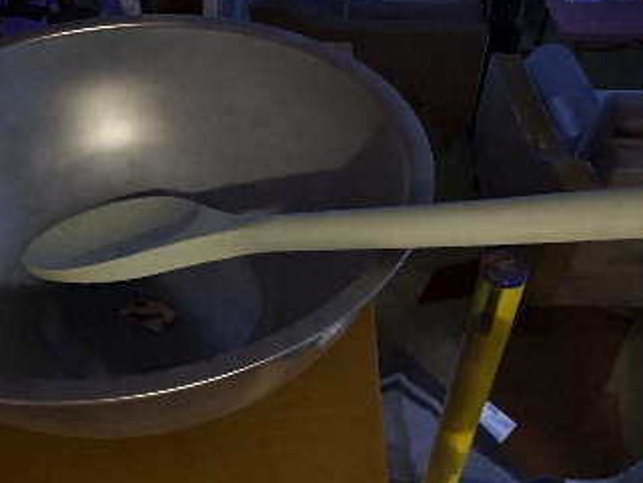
<question>Of the two, the yellow post at <449, 449> and the long-handled utensil at <87, 255>, which one is farther back?
(A) the yellow post (B) the long-handled utensil</question>
<answer>(A) the yellow post</answer>
<question>Estimate the distance from the camera to point <43, 251>.
(A) 44 cm (B) 27 cm</question>
<answer>(B) 27 cm</answer>
<question>Guess how far point <115, 41> is from the lens.
(A) 15 cm (B) 8 cm (C) 29 cm</question>
<answer>(C) 29 cm</answer>
<question>From the camera's point of view, is point <557, 245> more than 81 cm away?
(A) No (B) Yes</question>
<answer>(B) Yes</answer>
<question>Say the depth of point <89, 315>.
(A) 26 cm (B) 14 cm</question>
<answer>(A) 26 cm</answer>
<question>Depth of point <375, 421> from the viewer?
(A) 24 cm (B) 13 cm</question>
<answer>(A) 24 cm</answer>
<question>Measure how far the long-handled utensil at <87, 255> and point <557, 245> are from each other.
(A) 305 cm (B) 177 cm (C) 60 cm (D) 103 cm</question>
<answer>(B) 177 cm</answer>
